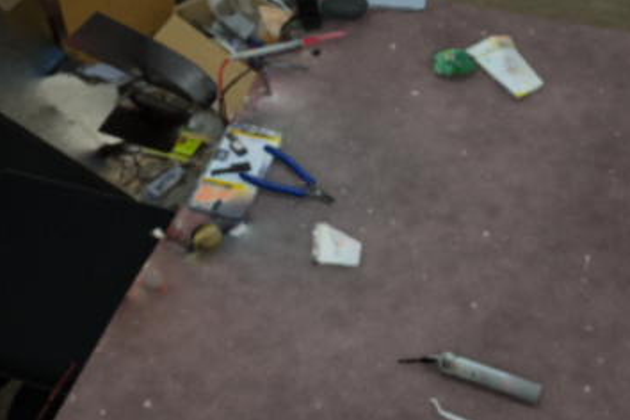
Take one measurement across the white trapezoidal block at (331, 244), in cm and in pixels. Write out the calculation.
True span ≈ 5.7 cm
Endpoints: (313, 243), (361, 246)
Span in the image = √((361 - 313)² + (246 - 243)²) = 48 px
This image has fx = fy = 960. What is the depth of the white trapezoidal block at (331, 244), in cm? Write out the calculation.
Distance from the camera = focal length · true span / span in the image = 960 · 5.7 / 48 = 114.0 cm
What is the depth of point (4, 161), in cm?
201.0
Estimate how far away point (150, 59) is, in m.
1.49
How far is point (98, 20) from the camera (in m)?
1.58
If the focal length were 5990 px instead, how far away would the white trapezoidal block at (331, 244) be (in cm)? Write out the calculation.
Distance from the camera = focal length · true span / span in the image = 5990 · 5.7 / 48 = 711.3 cm
